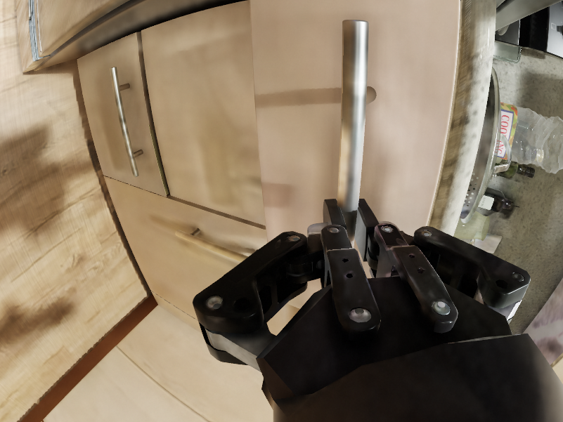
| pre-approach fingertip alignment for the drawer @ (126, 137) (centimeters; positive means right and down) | [-31.4, -1.4] |
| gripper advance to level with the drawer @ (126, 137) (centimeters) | 28.3 |
